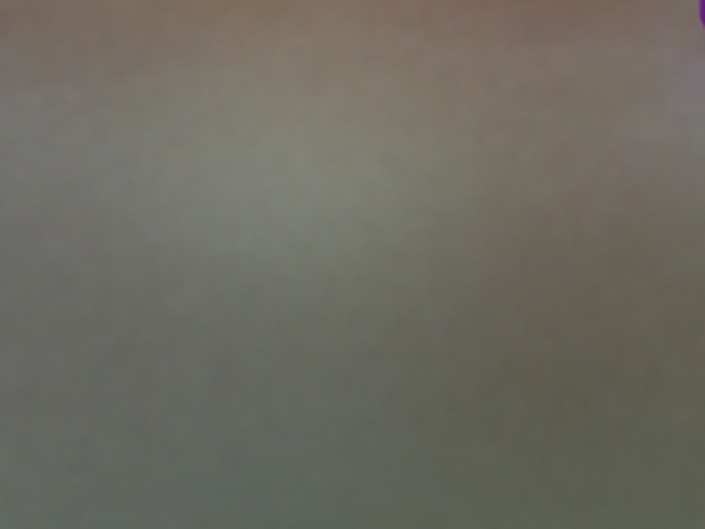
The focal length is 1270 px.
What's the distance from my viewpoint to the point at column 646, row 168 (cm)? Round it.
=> Its depth is about 37 cm.
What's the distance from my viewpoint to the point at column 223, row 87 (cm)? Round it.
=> Its depth is about 41 cm.
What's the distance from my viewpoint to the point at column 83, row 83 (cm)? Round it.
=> Its depth is about 41 cm.
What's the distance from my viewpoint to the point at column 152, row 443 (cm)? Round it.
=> Its depth is about 27 cm.
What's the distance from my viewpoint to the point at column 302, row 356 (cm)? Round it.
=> Its depth is about 29 cm.
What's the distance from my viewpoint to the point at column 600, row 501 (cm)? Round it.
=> Its depth is about 26 cm.
